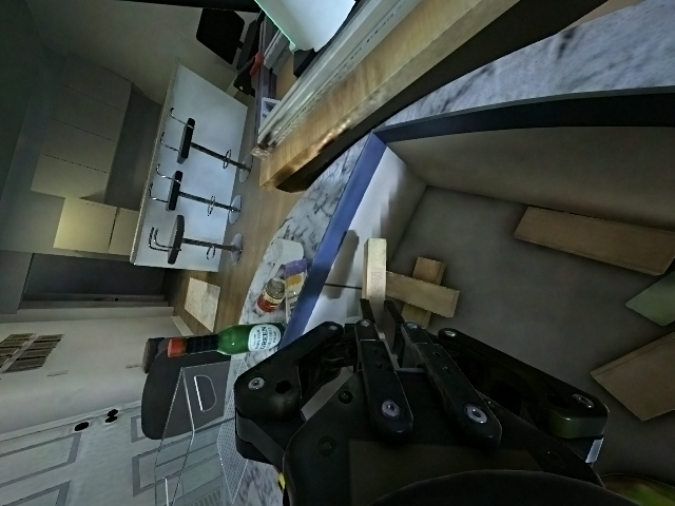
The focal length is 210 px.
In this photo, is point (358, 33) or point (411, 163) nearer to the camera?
point (411, 163)

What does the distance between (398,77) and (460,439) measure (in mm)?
334

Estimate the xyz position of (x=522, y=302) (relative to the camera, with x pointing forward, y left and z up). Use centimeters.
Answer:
(17.9, -15.6, -4.1)

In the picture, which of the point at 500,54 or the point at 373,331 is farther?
the point at 500,54

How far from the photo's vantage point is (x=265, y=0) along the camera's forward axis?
0.276 meters

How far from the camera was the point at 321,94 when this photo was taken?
0.344 meters

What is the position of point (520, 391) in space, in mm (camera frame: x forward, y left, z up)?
(84, -73, -55)

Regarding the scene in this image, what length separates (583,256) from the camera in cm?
15.9

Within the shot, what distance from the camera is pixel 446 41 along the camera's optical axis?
22.4 cm

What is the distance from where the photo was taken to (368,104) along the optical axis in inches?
11.50

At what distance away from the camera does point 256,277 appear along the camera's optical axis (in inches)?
21.19

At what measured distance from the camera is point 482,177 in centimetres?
18.2

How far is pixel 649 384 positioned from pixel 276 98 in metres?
0.657

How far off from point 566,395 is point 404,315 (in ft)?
0.522

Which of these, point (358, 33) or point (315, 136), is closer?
point (358, 33)

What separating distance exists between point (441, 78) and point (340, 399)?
0.384 m

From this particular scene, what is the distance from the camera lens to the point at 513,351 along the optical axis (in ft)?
0.585

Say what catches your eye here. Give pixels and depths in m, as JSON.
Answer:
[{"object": "green bottle", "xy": [228, 342], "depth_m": 0.342}, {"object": "wooden block", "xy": [378, 283], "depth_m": 0.162}, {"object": "red lidded jar", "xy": [275, 296], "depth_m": 0.402}]
